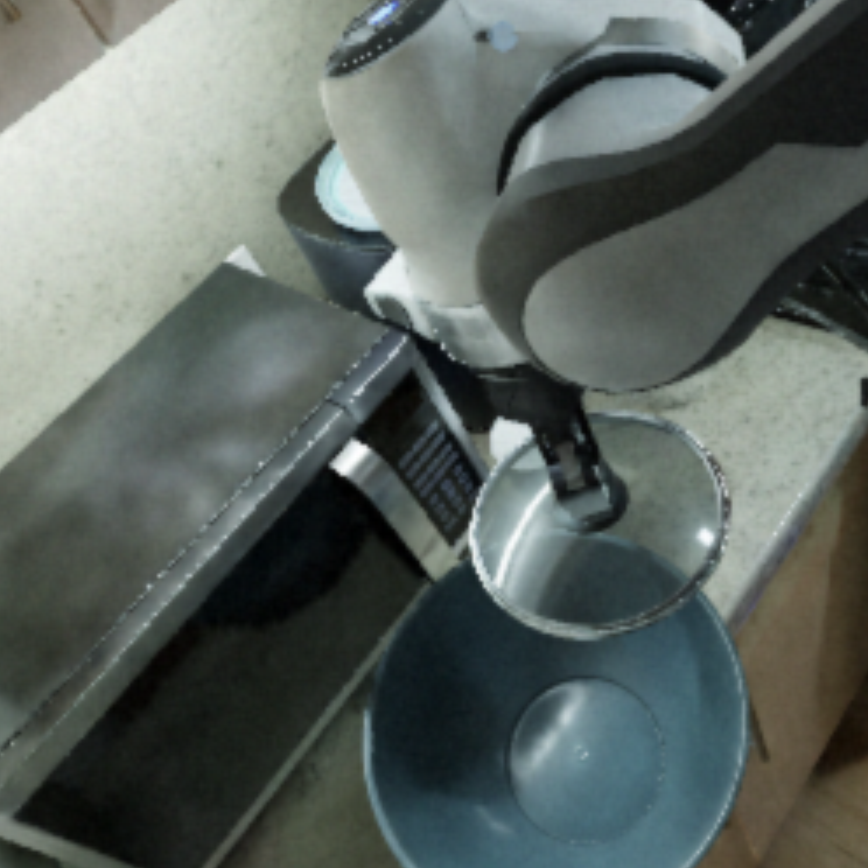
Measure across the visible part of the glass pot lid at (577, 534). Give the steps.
Physical size ≈ 18.6 cm
Opposite edges: (478, 573), (723, 478)
Size in the image = √((723 − 478)² + (573 − 478)²) = 263 px
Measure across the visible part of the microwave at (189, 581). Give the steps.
Physical size ≈ 40.2 cm
Opposite edges: (45, 427), (325, 726)
Size in the image = √((325 − 45)² + (726 − 427)²) = 410 px
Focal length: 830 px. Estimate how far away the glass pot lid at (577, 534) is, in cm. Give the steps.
Distance from the camera = focal length × physical size / size in the image = 830 × 18.6 / 263 = 58.7 cm
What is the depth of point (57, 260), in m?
0.841
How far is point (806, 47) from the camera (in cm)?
22.0
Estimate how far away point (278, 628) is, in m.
0.700
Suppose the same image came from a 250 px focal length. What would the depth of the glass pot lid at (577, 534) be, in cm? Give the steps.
Distance from the camera = focal length × physical size / size in the image = 250 × 18.6 / 263 = 17.7 cm
